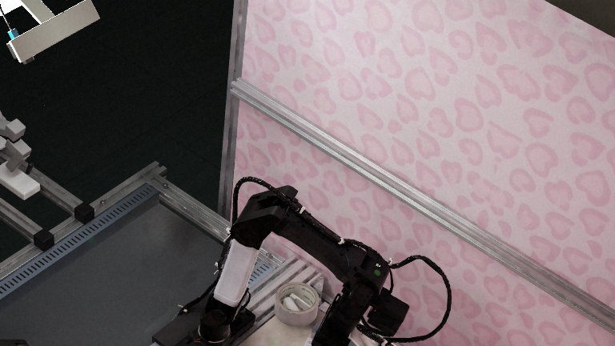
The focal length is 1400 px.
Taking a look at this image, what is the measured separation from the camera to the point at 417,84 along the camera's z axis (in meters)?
2.712

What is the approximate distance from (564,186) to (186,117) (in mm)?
2337

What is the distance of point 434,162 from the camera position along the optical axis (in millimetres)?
2783

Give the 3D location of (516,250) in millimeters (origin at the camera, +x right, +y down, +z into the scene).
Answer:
(407, 150, 2726)

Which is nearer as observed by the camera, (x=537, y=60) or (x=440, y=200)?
(x=537, y=60)

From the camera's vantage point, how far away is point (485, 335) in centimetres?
292.7

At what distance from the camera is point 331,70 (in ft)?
9.357

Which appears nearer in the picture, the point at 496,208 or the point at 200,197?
the point at 496,208

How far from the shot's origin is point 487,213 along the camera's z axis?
275.1cm

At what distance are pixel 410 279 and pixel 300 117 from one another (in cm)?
42.0

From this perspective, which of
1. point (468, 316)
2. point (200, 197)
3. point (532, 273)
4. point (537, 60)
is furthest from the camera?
point (200, 197)

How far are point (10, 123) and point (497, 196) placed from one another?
1128 mm

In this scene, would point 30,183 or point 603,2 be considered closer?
point 603,2

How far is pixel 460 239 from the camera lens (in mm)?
2841

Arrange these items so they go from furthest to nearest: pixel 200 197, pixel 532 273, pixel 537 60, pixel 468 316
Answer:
pixel 200 197, pixel 468 316, pixel 532 273, pixel 537 60

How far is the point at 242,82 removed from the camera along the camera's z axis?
303.3 centimetres

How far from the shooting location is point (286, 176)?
3114mm

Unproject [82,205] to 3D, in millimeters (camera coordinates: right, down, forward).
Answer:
(-518, 75, 3230)

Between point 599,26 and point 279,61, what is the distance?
681 millimetres

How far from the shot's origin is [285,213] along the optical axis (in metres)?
2.664

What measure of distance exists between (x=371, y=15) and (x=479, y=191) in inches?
15.85

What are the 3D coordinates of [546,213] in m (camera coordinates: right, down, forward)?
(0.450, 0.076, 2.641)

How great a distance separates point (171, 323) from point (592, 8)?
1115mm
